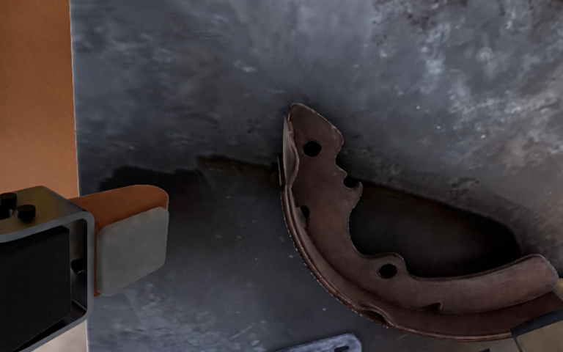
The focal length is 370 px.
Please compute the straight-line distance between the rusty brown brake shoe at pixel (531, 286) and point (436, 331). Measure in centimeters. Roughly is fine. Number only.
7
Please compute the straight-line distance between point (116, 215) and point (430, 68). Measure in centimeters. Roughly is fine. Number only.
16
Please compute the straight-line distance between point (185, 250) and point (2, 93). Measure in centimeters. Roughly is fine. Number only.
64
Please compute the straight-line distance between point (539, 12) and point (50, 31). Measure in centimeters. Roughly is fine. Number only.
69
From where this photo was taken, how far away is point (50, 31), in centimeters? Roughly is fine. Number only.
61
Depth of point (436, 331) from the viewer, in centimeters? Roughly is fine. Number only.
21
